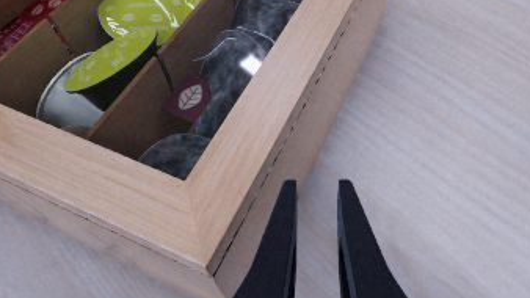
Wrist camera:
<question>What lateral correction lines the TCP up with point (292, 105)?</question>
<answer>0.010 metres left, approximately.</answer>
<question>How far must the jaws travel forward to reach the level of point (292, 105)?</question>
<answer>Looks like 0.056 metres.</answer>
